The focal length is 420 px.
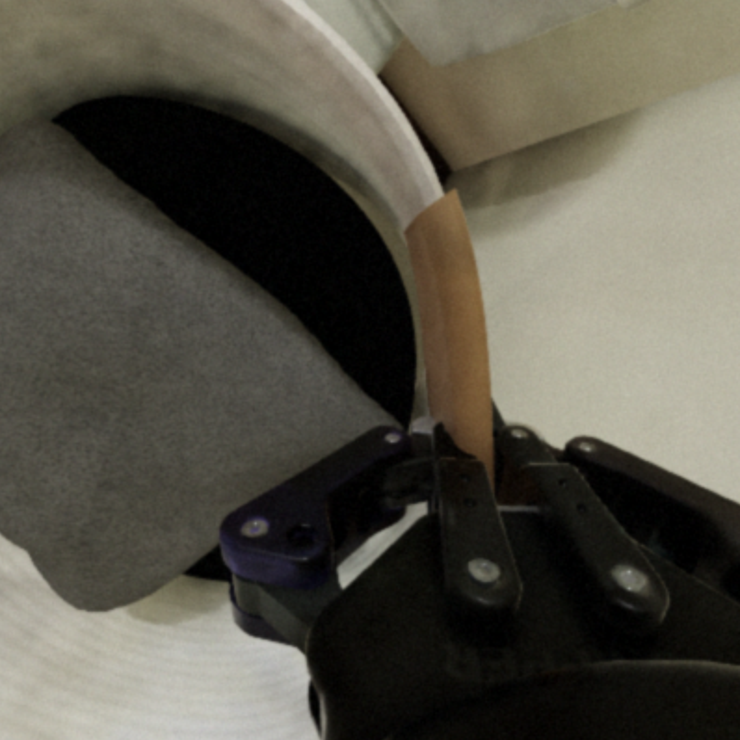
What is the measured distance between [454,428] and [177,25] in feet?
0.608

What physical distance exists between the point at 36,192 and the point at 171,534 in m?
0.182

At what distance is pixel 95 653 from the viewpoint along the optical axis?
0.302m

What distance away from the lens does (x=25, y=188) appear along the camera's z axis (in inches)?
7.53

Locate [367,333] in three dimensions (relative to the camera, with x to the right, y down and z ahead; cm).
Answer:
(0.1, -2.3, 30.2)

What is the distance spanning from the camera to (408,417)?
0.990ft

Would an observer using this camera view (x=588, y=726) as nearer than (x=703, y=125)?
Yes

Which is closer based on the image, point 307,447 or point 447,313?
point 447,313

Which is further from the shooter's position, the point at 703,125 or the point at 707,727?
the point at 703,125

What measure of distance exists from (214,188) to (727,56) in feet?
2.530

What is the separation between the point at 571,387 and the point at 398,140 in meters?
0.497

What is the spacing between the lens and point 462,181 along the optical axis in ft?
3.699

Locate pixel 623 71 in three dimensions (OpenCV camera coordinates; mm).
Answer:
(429, -490, 714)

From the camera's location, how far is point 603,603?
66 mm

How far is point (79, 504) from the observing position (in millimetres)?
217

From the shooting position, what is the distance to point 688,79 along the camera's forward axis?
0.663 meters

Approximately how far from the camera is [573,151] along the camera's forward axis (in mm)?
819

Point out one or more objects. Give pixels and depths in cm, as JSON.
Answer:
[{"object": "gray towel", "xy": [56, 307], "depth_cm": 19.2}]
